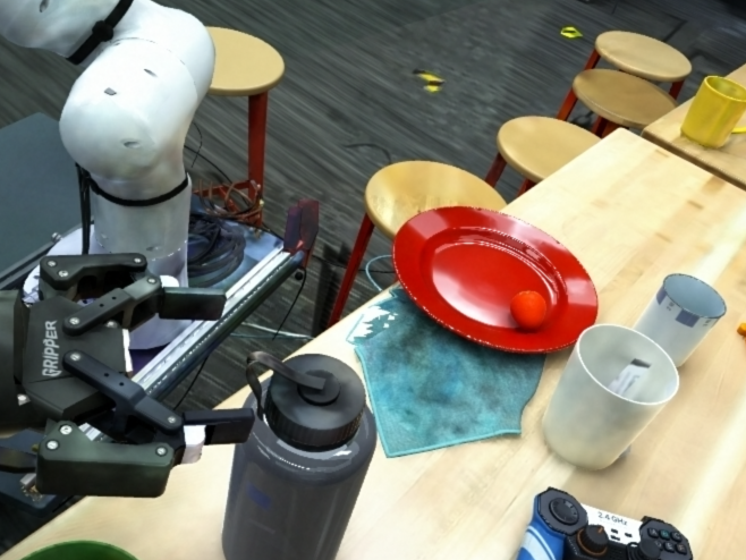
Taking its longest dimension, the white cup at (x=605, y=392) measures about 5.7 inches.
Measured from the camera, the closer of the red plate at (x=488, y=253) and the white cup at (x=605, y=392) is the white cup.
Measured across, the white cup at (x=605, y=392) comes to 3.5 inches.
